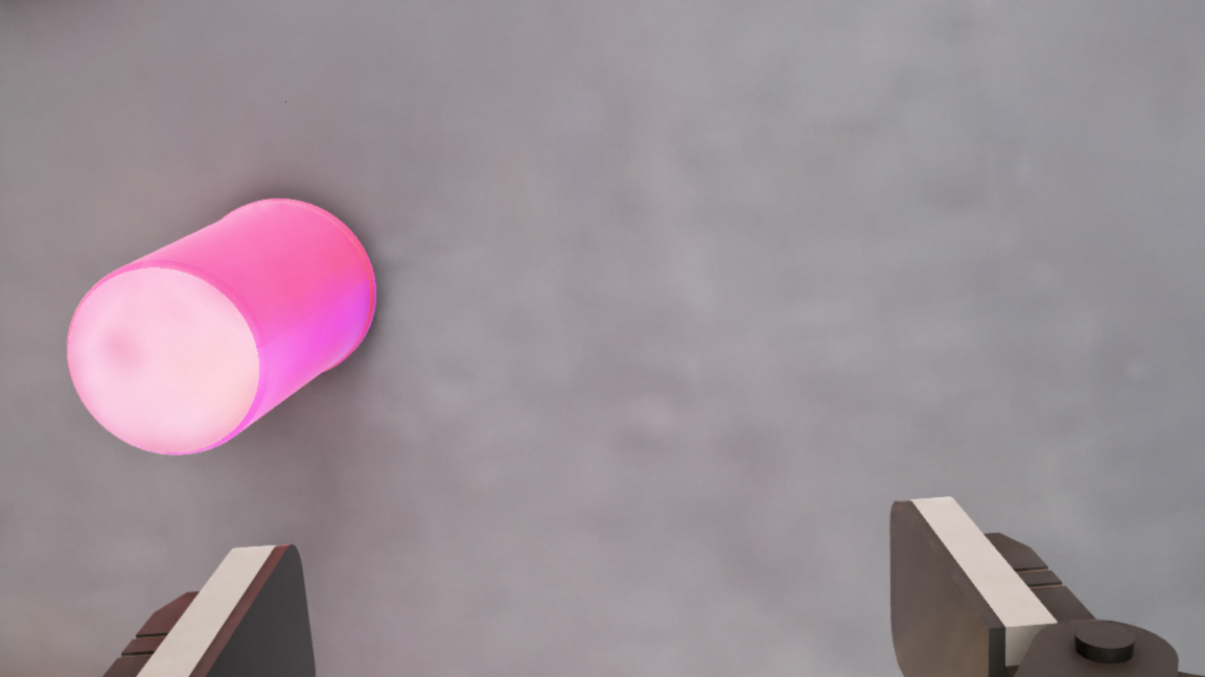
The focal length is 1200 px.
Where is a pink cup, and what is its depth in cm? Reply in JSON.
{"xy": [137, 365], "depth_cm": 16.8}
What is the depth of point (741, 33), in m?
0.209
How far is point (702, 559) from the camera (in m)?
0.232
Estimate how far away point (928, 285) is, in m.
0.219
